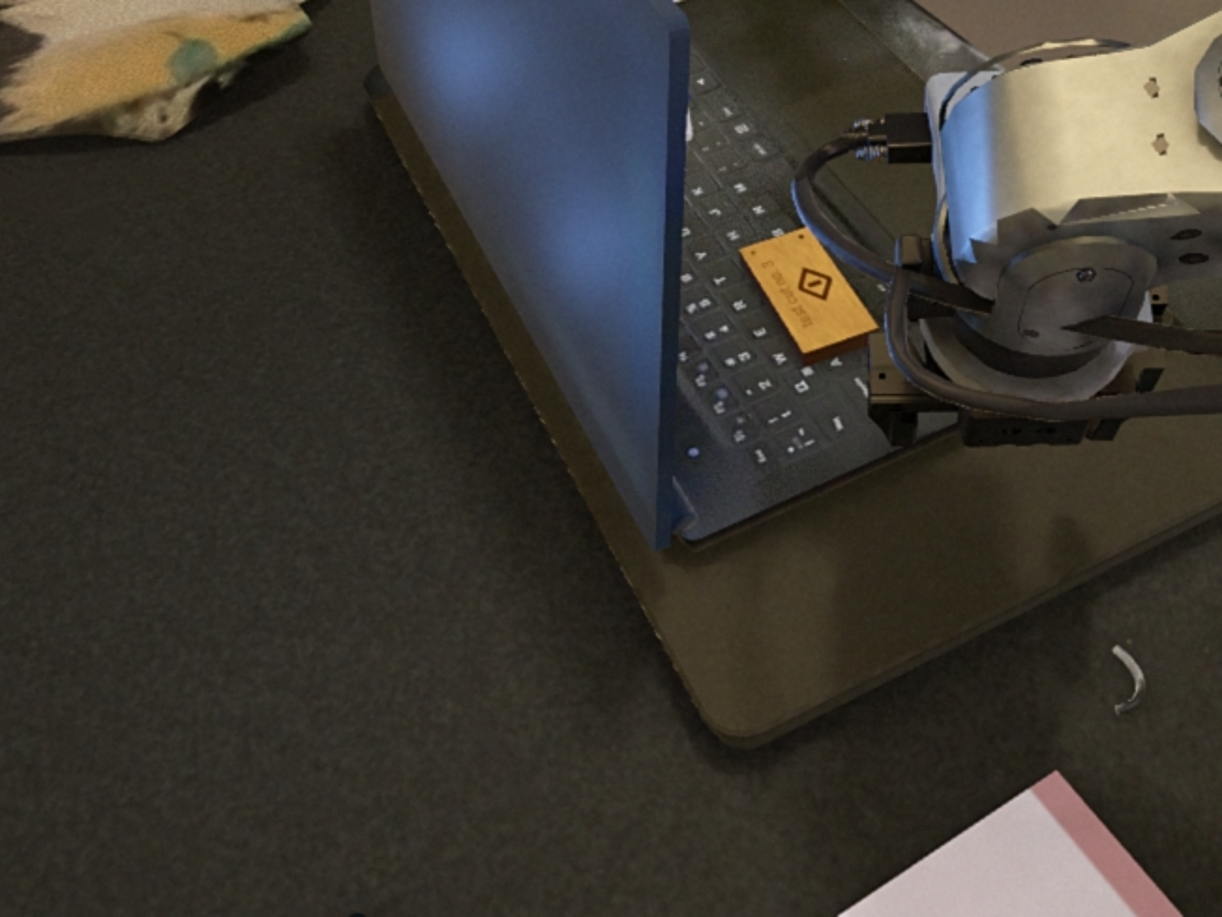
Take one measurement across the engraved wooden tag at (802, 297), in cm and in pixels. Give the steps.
Physical size ≈ 3.6 cm
Opposite edges: (772, 316), (841, 274)
Size in pixels = √((841 − 772)² + (316 − 274)²) = 81 px
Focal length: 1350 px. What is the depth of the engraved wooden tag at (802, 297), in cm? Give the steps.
Depth = focal length × physical size / size in pixels = 1350 × 3.6 / 81 = 60.0 cm
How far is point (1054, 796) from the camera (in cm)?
45.4
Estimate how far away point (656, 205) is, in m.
0.388
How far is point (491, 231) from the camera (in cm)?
58.6
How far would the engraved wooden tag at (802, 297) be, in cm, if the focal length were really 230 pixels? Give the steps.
Depth = focal length × physical size / size in pixels = 230 × 3.6 / 81 = 10.2 cm
